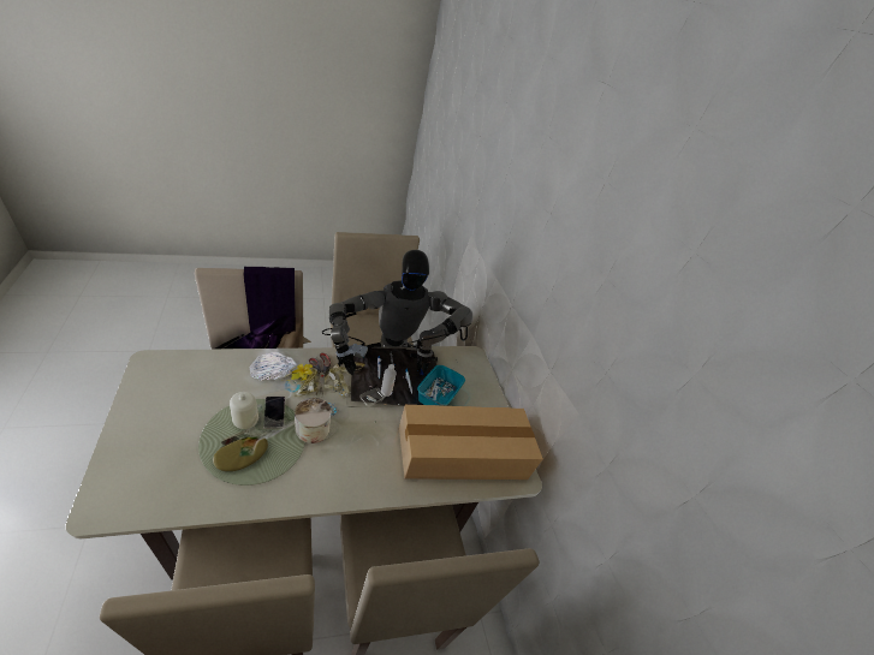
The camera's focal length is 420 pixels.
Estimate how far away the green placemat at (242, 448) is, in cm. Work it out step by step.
Actual size: about 36.0 cm
Endpoints: (201, 436), (294, 463)
Size in the image = sqrt((294 - 201)^2 + (463 - 436)^2) = 97 px
Depth = focal length * actual size / size in the image = 420 * 36.0 / 97 = 155.9 cm
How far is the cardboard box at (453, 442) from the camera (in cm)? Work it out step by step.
Actual size: about 50.0 cm
Endpoints: (400, 442), (537, 442)
Size in the image = 537 - 400 = 137 px
Depth = focal length * actual size / size in the image = 420 * 50.0 / 137 = 153.3 cm
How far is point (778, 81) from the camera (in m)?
0.80
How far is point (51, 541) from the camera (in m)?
1.93
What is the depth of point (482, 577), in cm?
113.0
